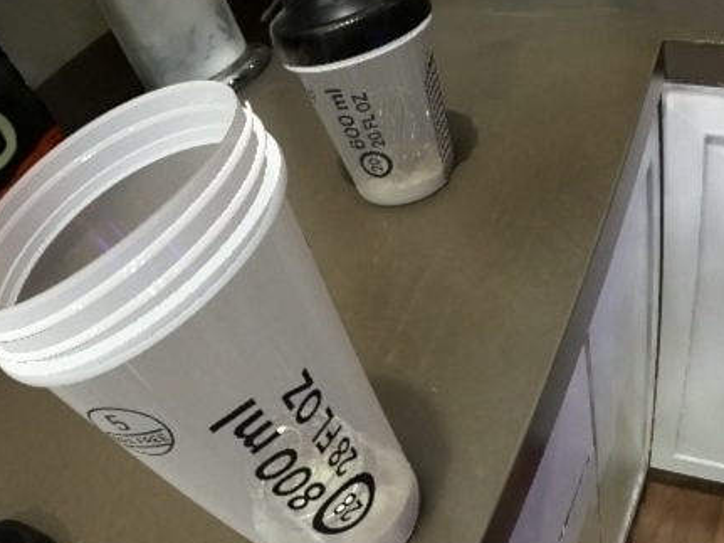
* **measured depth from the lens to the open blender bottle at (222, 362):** 6 inches
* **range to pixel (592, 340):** 16 inches
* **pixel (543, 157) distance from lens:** 16 inches
